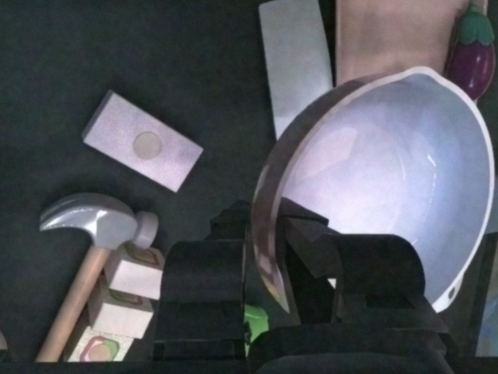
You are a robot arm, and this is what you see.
**Question:** What left-right and up-down translation of the end effector aligns it with the purple eggplant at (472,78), leaving depth alone? (in cm) Format: JSON Use signs: + is right and up.
**Answer:** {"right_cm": 19.4, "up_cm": 3.5}

**Question:** In the gripper frame, how far must I translate up or down so I'm aligned with the hammer at (106,222)? (in cm) Format: JSON Use signs: + is up.
**Answer:** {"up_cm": -4.4}

**Question:** Is the white block at (114,125) less than 9.5 cm from where the fingers end? Format: JSON
**Answer:** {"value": false}

**Question:** The hammer at (106,222) sideways from the fingers: how far? (in cm) Format: JSON Count right as positive.
**Answer:** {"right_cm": -8.8}

